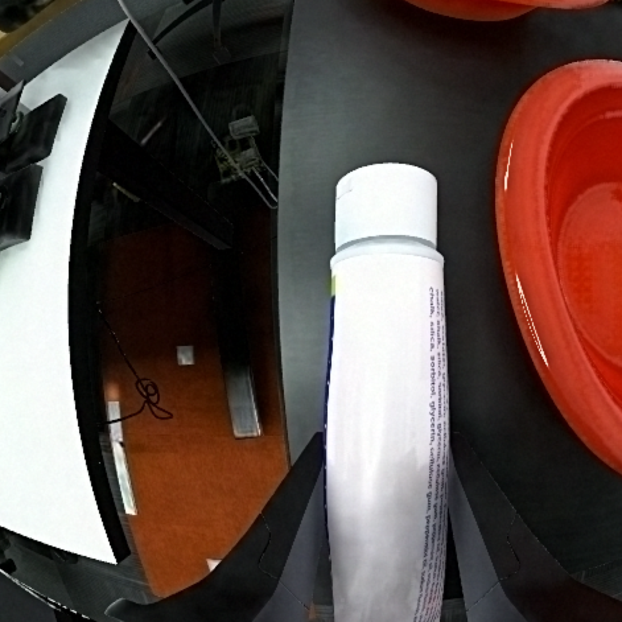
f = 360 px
Query: Along the viewing direction, how far away is the toothpaste tube near (x=383, y=350)? (in meters) Use a full sentence.
Result: The toothpaste tube near (x=383, y=350) has a depth from the camera of 0.082 metres.
Query: how far is the surface at (x=365, y=149) from the toothpaste tube near (x=383, y=350) in real life
(in meters) Use a full sentence.
Result: The segment joining the toothpaste tube near (x=383, y=350) and the surface at (x=365, y=149) has a length of 0.106 metres.
Query: Estimate how far from the lens the surface at (x=231, y=453) is. (in meters) Use a full sentence.
Result: The range from the camera to the surface at (x=231, y=453) is 0.902 metres.
Query: What's farther from the viewpoint: the surface at (x=517, y=370) or the surface at (x=365, y=149)? Use a full sentence.
Result: Comparing the surface at (x=365, y=149) and the surface at (x=517, y=370), the more distant object is the surface at (x=365, y=149).
Query: How far away from the viewer does the surface at (x=510, y=230) sit? (in meters) Use a full sentence.
Result: The depth of the surface at (x=510, y=230) is 0.085 metres.
Query: The surface at (x=46, y=122) is it farther from camera than the surface at (x=281, y=145)? Reply YES or NO.
Result: YES.
Query: Estimate how far from the lens the surface at (x=328, y=103) is. (in meters) Use a full sentence.
Result: Seen from the camera, the surface at (x=328, y=103) lies at a depth of 0.156 metres.
Query: Tell me how far it is between the surface at (x=46, y=122) and the surface at (x=231, y=453). (in meters) Use a full sentence.
Result: From the surface at (x=46, y=122) to the surface at (x=231, y=453) it is 0.849 metres.
